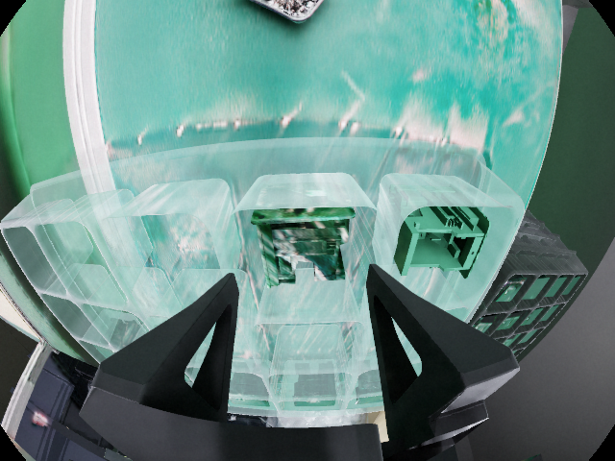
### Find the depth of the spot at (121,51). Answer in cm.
around 11.4 cm

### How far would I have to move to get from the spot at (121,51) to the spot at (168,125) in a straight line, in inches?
around 3.0 in

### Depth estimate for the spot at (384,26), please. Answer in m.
around 0.118 m

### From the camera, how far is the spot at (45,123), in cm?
around 13.4 cm

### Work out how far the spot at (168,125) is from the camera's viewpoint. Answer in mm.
around 152 mm

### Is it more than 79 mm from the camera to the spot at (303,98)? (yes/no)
yes

